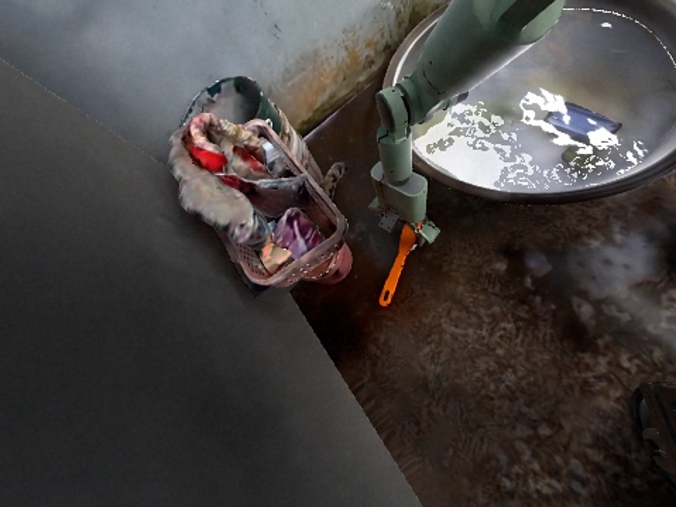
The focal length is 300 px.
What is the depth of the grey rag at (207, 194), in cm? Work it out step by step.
True span ≈ 5.2 cm
Opposite edges: (187, 211), (223, 182)
Span in the image = √((223 - 187)² + (211 - 182)²) = 46 px
Depth = focal length · true span / span in the image = 300 · 5.2 / 46 = 33.9 cm
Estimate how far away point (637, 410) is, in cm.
45.0
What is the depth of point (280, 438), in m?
0.246
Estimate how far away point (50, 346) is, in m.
0.150
